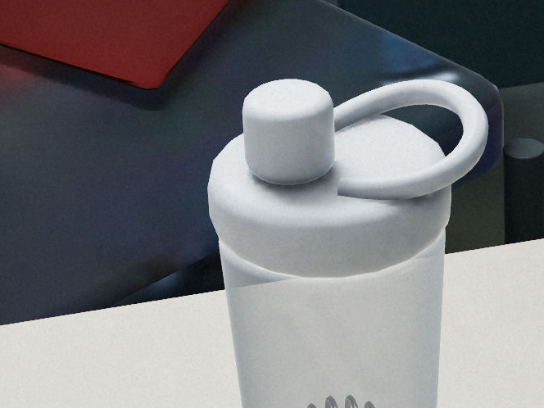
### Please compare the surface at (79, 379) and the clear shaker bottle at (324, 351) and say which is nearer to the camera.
clear shaker bottle at (324, 351)

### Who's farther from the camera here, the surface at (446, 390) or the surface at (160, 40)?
surface at (160, 40)

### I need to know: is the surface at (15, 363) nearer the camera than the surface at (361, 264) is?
Nope.

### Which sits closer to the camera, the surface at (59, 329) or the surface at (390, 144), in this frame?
surface at (390, 144)

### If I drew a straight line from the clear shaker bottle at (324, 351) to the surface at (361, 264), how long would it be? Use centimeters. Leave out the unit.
3.5

